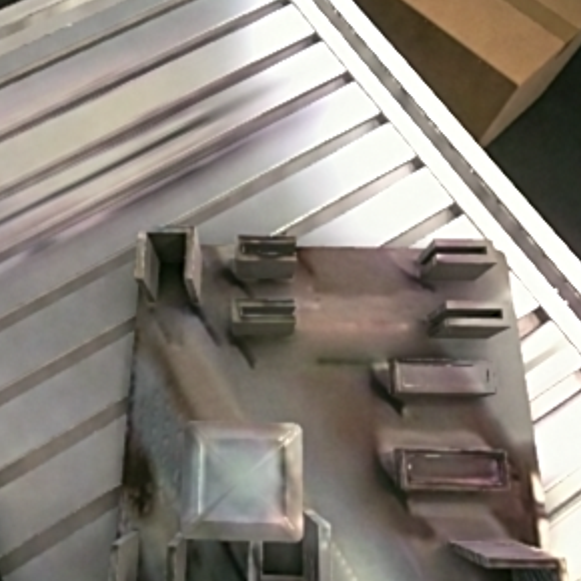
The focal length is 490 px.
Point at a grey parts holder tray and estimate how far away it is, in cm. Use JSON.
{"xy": [345, 415], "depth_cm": 26.4}
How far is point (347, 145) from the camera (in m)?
0.321
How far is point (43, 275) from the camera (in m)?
0.293
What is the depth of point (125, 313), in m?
0.286
